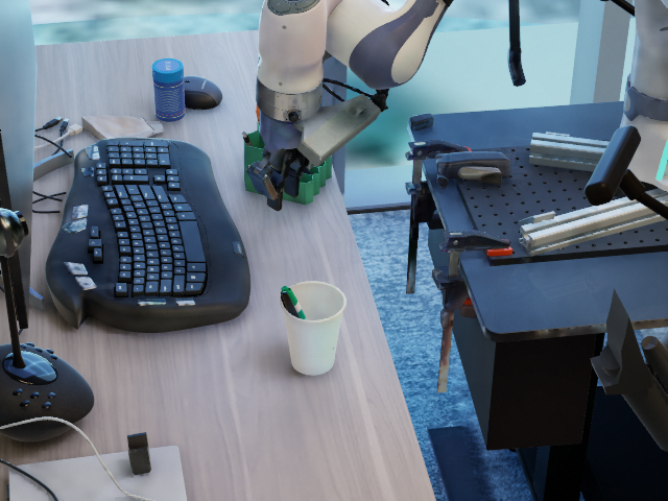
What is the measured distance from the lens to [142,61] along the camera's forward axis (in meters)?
2.925

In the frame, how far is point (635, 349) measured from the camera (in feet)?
6.760

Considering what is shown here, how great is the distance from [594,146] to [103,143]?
79.7 centimetres

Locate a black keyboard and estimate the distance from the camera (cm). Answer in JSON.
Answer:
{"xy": [120, 212], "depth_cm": 243.9}

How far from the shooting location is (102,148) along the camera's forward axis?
8.531 ft

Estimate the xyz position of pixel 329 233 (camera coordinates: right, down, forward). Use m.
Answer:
(-0.007, -0.027, 2.490)

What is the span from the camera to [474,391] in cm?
254.3

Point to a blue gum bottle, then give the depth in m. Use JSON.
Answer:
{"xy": [172, 105], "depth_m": 2.735}

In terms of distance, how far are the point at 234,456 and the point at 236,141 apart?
30.34 inches

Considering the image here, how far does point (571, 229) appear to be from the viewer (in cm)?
242.1

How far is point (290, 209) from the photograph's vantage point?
254.2 cm

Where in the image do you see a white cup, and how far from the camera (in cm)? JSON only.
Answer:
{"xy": [306, 357], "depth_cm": 219.1}

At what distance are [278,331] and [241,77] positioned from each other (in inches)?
28.76

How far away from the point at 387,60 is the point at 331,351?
420 mm

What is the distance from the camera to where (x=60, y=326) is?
7.532 ft

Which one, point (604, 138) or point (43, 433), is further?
point (604, 138)

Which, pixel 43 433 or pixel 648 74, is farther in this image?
pixel 648 74

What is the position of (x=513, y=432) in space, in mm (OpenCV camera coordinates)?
(274, 278, 2456)

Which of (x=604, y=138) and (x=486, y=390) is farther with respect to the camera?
(x=604, y=138)

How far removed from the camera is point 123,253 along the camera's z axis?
7.723 ft
